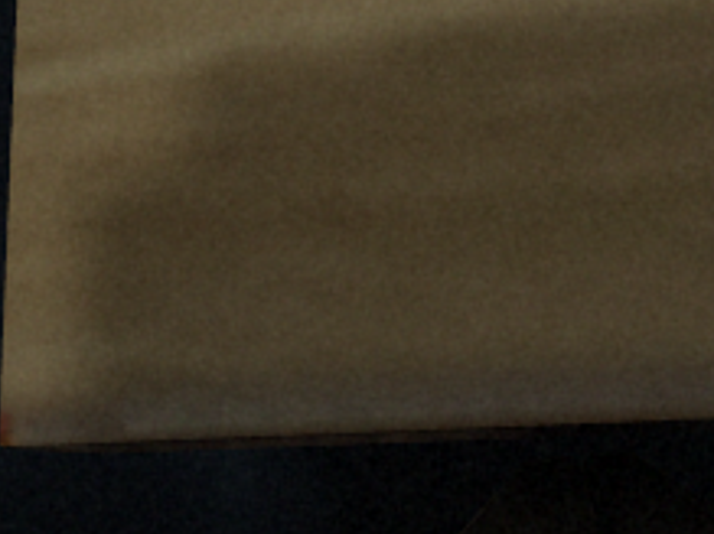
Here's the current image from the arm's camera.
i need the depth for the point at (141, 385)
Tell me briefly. About 4.4 in.
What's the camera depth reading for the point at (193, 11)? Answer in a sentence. The depth is 4.5 in.
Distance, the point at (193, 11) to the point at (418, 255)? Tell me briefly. Around 1.1 in, point to point.
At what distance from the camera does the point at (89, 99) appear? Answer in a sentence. It's roughly 4.6 in from the lens.
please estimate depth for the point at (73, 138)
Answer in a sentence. I'd say 4.6 in.
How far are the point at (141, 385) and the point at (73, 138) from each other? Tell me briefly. 0.8 in or so.
